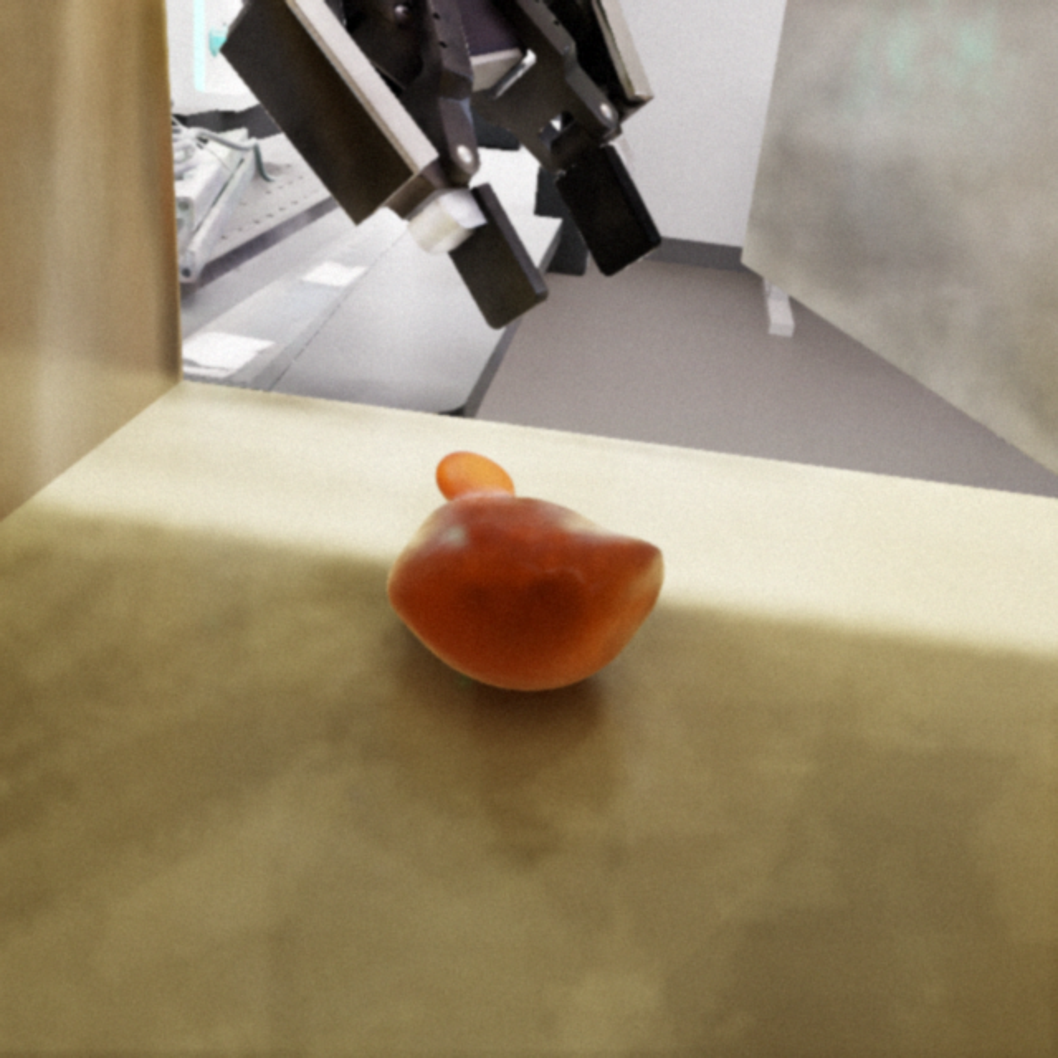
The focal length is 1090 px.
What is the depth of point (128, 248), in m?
0.257
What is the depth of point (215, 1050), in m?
0.118
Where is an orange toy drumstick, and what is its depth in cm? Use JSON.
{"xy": [480, 556], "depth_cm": 16.8}
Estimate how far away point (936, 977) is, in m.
0.137
